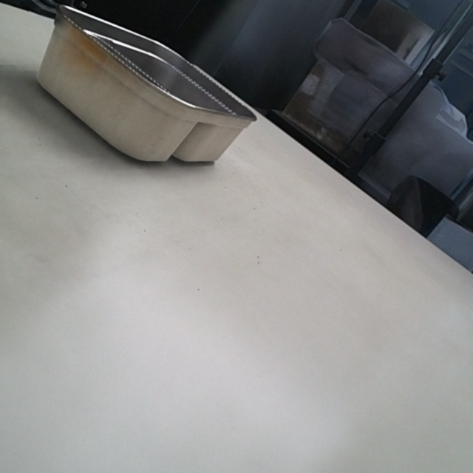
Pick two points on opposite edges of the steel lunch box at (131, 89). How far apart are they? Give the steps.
True size: about 20.3 cm
Edges: (53, 30), (220, 156)
Size in pixels = sqrt((220 - 53)^2 + (156 - 30)^2) = 209 px
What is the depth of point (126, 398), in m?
0.23
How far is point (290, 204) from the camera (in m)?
0.67
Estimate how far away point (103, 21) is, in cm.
52.9
